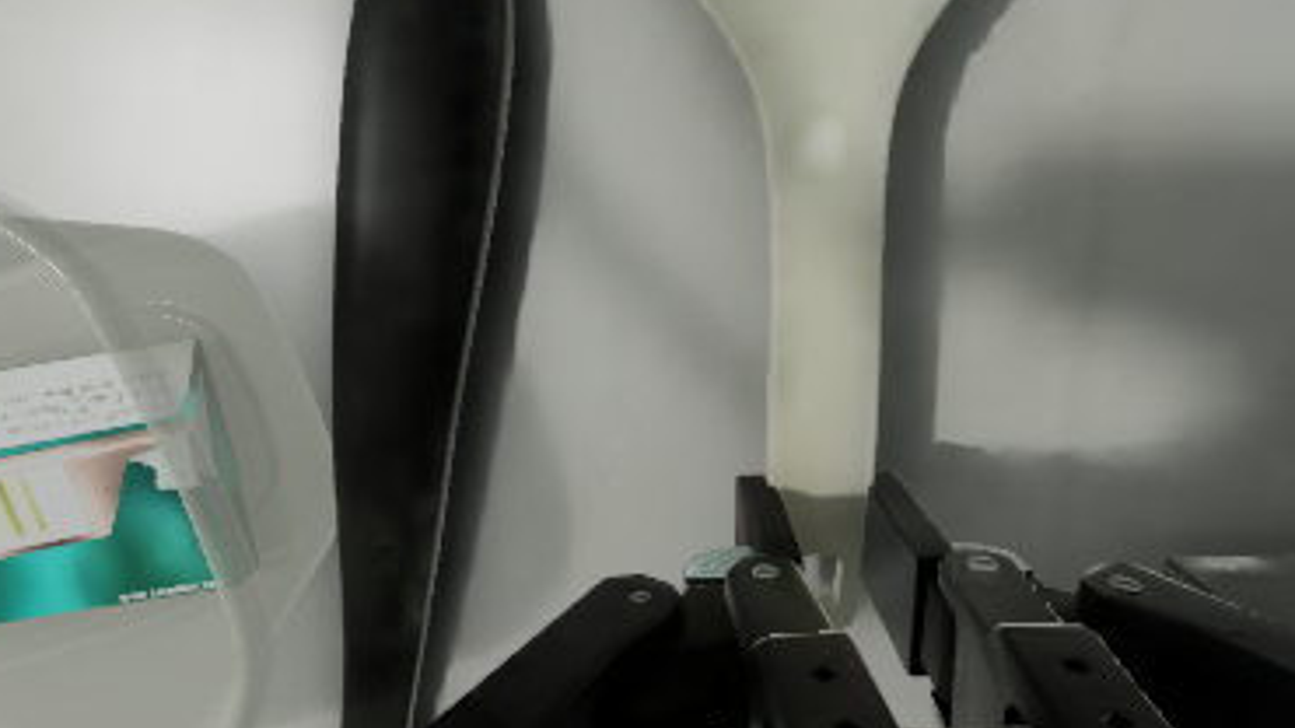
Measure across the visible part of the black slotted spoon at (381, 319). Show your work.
Physical size: about 2.9 cm
Edges: (332, 315), (471, 327)
Apparent size = sqrt((471 - 332)^2 + (327 - 315)^2) = 140 px
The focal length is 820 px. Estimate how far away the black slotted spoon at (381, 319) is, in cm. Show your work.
Distance = focal length * physical size / apparent size = 820 * 2.9 / 140 = 17.0 cm
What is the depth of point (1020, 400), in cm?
19.4
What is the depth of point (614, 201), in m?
0.186
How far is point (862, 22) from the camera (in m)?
0.154
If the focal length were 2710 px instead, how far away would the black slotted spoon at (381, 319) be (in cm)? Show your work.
Distance = focal length * physical size / apparent size = 2710 * 2.9 / 140 = 56.1 cm
